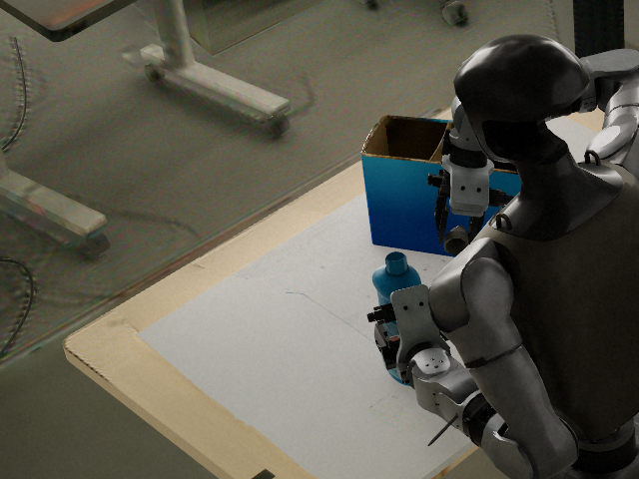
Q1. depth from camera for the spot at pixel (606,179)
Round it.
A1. It's 6 feet away.

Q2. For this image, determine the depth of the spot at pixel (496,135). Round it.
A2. Estimated at 6 feet.

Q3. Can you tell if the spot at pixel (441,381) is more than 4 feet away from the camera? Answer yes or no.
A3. yes

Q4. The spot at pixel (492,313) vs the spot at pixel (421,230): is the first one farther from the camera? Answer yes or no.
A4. no

